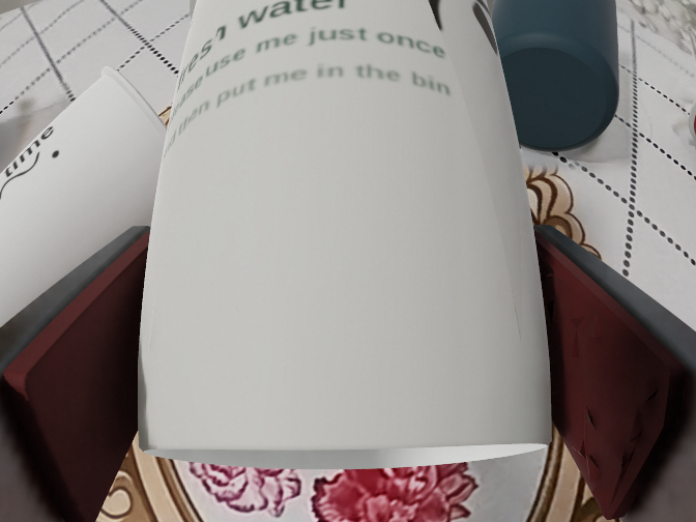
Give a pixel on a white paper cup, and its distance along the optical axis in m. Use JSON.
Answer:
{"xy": [393, 193], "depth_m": 0.045}

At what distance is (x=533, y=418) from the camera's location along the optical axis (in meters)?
0.04

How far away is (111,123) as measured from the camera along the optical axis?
5.20 inches

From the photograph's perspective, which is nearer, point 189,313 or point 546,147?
point 189,313

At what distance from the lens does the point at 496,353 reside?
0.141ft

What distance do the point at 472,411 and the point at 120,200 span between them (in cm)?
12.8

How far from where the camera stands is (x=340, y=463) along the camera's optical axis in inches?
3.27

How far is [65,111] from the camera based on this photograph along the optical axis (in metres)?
0.14

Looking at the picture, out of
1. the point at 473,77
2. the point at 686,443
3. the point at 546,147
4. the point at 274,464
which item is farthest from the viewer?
the point at 546,147

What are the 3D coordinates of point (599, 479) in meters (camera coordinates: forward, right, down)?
(0.048, 0.029, 0.026)

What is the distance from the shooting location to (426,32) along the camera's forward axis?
2.14 inches

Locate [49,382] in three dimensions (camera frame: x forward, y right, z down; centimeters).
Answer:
(4.0, -2.9, 1.2)

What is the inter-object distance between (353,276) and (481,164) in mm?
20

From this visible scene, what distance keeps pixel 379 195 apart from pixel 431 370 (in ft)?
0.05

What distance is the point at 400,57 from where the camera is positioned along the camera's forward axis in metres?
0.05

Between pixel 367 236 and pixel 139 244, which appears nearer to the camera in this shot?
pixel 367 236

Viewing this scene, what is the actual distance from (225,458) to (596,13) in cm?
21.8

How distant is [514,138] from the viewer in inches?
2.46
